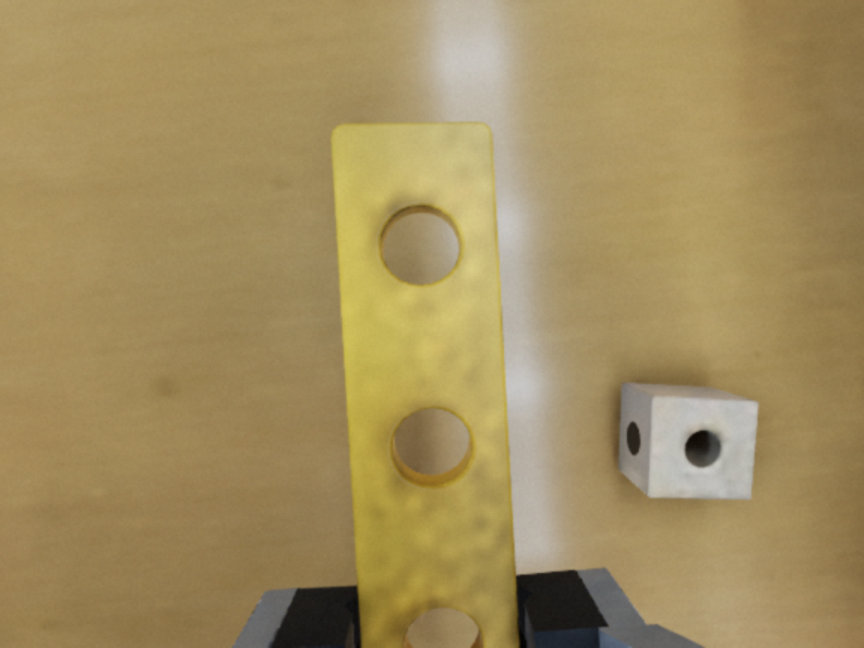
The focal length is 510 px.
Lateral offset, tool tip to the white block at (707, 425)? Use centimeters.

Best guess: 7.9 centimeters to the right.

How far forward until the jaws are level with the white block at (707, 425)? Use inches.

Around 2.5 inches to go.

